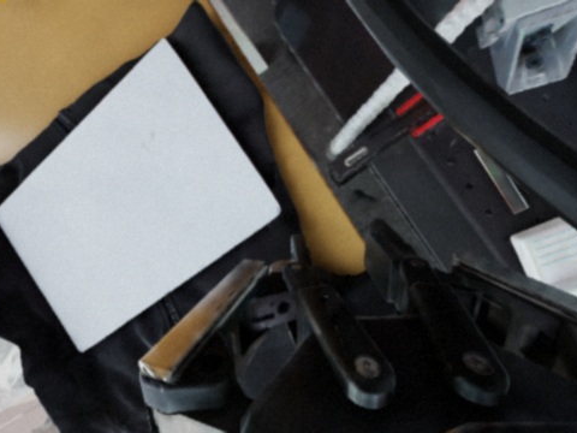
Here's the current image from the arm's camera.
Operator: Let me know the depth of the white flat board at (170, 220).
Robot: around 294 millimetres
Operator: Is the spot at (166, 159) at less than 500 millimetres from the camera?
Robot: yes
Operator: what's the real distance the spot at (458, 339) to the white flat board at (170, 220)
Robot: around 273 millimetres
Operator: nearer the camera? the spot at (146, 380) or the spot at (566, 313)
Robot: the spot at (146, 380)
